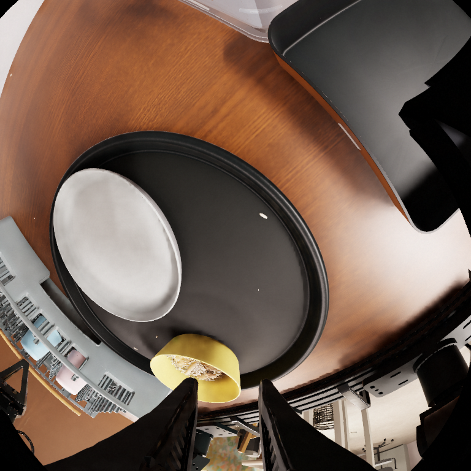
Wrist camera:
You're trying to reach the spot at pixel (139,326). Move left or right? Use a full sentence. From the hand's current position, the spot at pixel (139,326) is to the left.
You're trying to reach the yellow bowl at (185,348). Move left or right? Use a full sentence. From the hand's current position, the yellow bowl at (185,348) is to the left.
You're trying to reach the light grey plate at (99,256). Move left or right? Use a full sentence. From the hand's current position, the light grey plate at (99,256) is to the left.
You're trying to reach the spot at pixel (320,139). Move left or right? Use a full sentence. From the hand's current position, the spot at pixel (320,139) is to the right.
